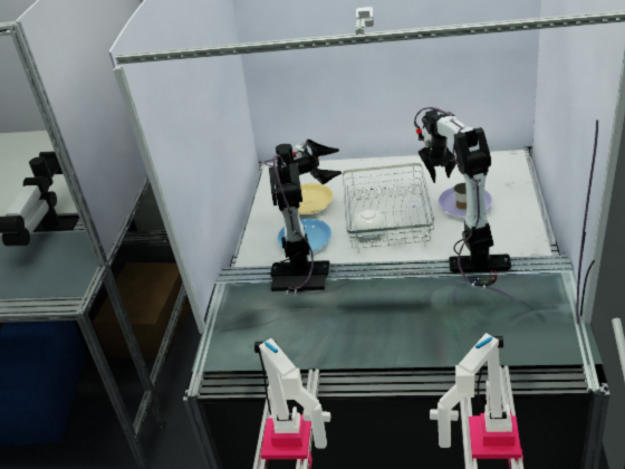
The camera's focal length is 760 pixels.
> Taking 5.5 m as the threshold, is pixel 234,412 beyond it from the camera? Answer in JSON.
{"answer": false}
> Which one's further back, pixel 537,460 or pixel 113,97? Answer in JSON.
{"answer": "pixel 113,97"}
> Tell me the distance from the viewpoint to pixel 104,122. Measure in m. Answer in JSON.
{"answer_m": 2.86}
> How much distance separates the camera from pixel 249,376 in m? Answer in JSON.
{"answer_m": 2.27}
> Determine the distance from pixel 18,313 to pixel 564,331. Measure in m. Answer in JSON.
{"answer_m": 1.81}
> what is distance between pixel 104,122 and pixel 249,376
Measure in m. Answer in JSON.
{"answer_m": 1.19}
> What distance is pixel 18,313 from the camera at in m? Answer in JSON.
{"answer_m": 2.65}
> Give me the direct distance from pixel 537,460 to pixel 234,412. Measure in m. Answer in JSON.
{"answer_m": 0.95}
